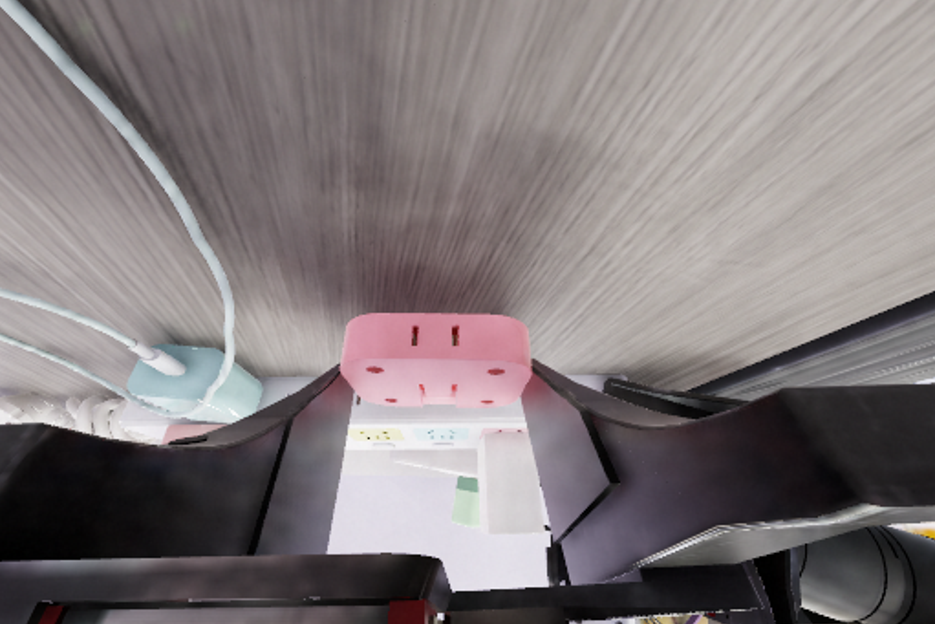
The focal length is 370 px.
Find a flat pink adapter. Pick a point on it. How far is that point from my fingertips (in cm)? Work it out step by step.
Where the fingertips would meet: pixel (437, 356), depth ≈ 14.5 cm
Flat pink adapter: pixel (383, 372), depth ≈ 12.3 cm
Forward = object depth - fingertip depth = 12.3 - 14.5 = -2.2 cm
Right of the fingertips ≈ -1.7 cm
Down from the fingertips ≈ 0.5 cm
Straight-line distance = √(forward² + right² + down²) = √((-2.2)² + (-1.7)² + 0.5²) = 2.8 cm
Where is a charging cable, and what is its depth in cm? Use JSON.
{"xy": [90, 90], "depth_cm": 7.4}
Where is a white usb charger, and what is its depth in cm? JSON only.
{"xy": [515, 465], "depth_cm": 21.5}
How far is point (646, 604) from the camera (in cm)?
6.8
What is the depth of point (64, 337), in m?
0.178
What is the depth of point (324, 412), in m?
0.114
